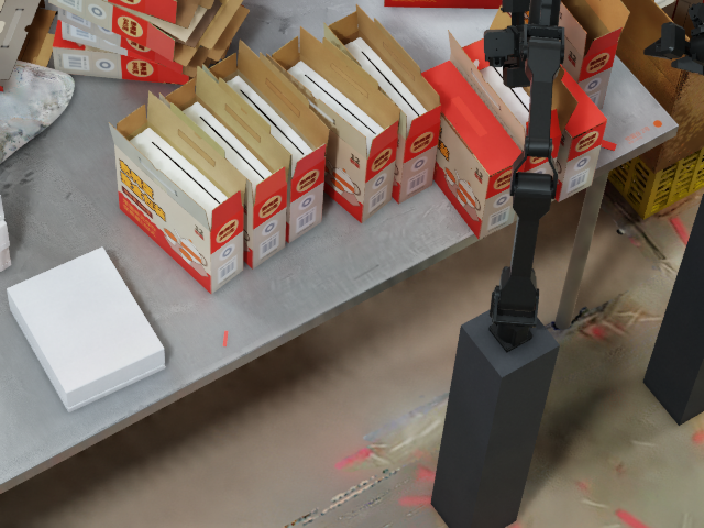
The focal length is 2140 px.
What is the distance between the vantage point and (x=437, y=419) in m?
4.975

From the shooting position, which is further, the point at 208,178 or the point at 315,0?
the point at 315,0

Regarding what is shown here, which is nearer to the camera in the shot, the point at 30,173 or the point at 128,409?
the point at 128,409

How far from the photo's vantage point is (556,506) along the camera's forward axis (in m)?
4.863

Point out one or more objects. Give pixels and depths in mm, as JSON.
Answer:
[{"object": "white container", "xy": [116, 339], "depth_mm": 4058}, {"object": "open box", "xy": [371, 188], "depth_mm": 4240}]

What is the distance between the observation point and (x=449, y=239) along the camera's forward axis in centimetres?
431.0

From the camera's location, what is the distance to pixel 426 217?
4.337 meters

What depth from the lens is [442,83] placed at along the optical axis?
166.98 inches

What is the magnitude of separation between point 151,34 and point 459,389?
954 mm

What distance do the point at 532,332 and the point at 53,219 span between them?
0.986 meters

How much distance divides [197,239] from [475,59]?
26.81 inches

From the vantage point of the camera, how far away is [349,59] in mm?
4132

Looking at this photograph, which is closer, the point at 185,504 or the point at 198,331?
the point at 198,331

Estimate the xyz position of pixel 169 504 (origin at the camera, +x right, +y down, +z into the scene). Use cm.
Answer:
(-41.2, 54.4, 483.2)

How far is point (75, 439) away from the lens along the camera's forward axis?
4.023 m

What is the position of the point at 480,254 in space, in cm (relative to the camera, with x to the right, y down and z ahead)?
(31.4, -2.3, 523.7)

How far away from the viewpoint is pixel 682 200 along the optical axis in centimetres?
535.2

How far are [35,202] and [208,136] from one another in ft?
1.600
